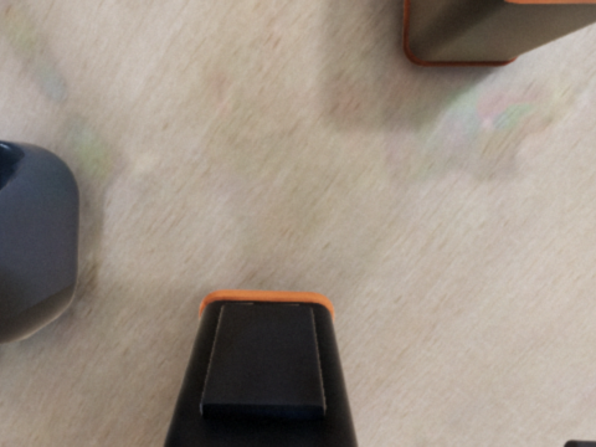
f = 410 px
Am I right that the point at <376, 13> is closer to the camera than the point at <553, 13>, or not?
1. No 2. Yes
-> 1. No
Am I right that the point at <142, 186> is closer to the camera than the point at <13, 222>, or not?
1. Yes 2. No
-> 2. No
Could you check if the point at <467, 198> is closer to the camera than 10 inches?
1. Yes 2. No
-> 1. Yes
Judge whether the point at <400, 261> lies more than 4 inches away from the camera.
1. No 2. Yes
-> 2. Yes
